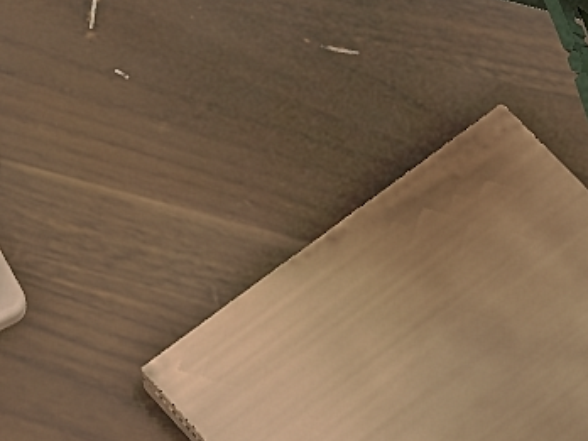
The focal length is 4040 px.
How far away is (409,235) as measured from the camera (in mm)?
1307

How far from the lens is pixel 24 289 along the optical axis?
4.326 ft

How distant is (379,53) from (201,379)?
0.464 feet

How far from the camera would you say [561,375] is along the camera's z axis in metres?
1.28

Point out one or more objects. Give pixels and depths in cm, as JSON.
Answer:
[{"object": "wooden board", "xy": [453, 409], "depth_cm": 127.6}]

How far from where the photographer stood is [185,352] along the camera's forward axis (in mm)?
1289

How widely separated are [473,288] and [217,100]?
0.383 ft

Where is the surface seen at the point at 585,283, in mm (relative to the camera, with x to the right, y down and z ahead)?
(93, 20, 1296)

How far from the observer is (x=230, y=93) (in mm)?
1351

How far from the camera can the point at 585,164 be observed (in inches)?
52.50

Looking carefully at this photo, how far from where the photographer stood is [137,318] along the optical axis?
1312mm

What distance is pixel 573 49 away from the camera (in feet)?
3.68

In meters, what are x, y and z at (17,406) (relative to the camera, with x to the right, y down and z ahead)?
(-0.089, 0.060, 1.298)

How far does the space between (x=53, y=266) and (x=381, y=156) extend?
11.4 cm

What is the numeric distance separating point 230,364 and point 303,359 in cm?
2.3
